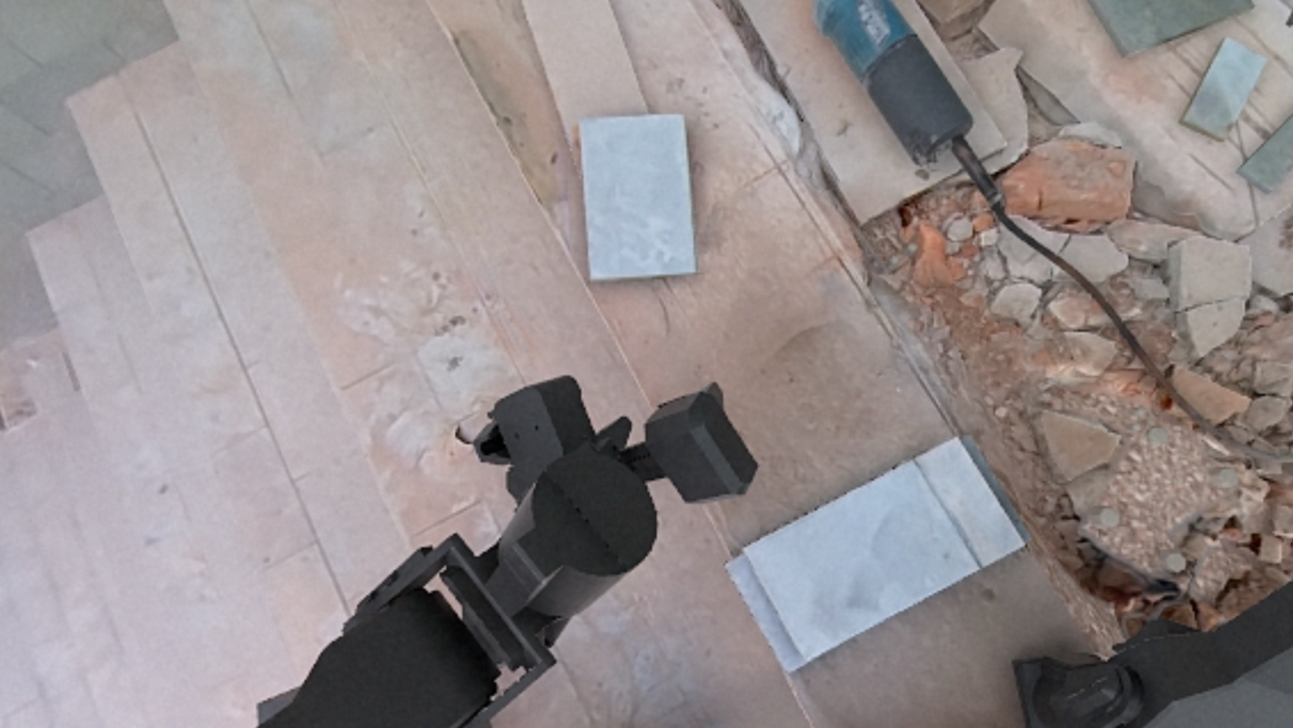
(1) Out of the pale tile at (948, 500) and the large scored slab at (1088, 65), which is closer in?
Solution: pale tile
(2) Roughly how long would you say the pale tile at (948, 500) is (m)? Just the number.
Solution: 0.198
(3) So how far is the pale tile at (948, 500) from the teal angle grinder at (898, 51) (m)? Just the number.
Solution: 0.414
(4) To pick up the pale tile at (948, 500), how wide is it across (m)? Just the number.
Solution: 0.100
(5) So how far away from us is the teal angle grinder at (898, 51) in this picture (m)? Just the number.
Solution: 0.562
